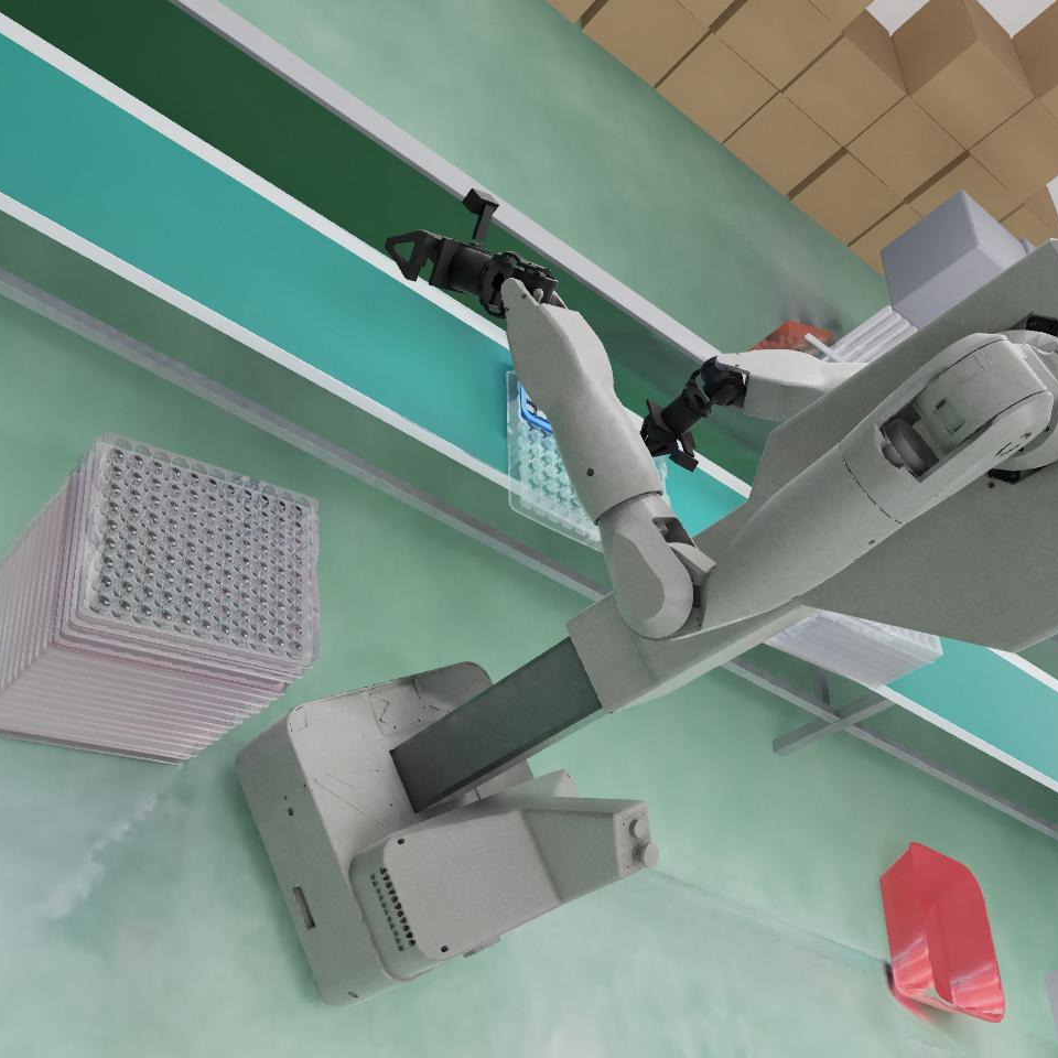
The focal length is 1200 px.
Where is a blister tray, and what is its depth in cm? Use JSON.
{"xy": [235, 572], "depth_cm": 185.8}
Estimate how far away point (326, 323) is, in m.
1.903
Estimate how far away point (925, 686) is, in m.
2.622
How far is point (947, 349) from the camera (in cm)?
122.4
